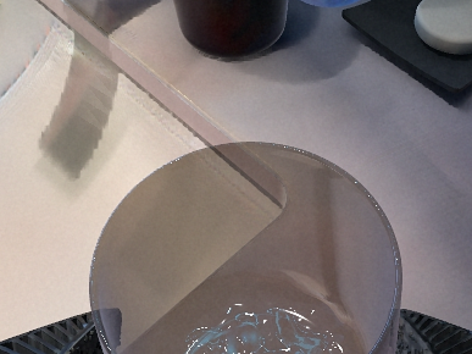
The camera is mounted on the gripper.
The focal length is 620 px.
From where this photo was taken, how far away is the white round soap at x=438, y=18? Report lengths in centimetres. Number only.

32.4

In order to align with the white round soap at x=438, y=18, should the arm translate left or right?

right

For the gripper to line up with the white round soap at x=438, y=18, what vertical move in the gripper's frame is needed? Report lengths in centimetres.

7.7 up

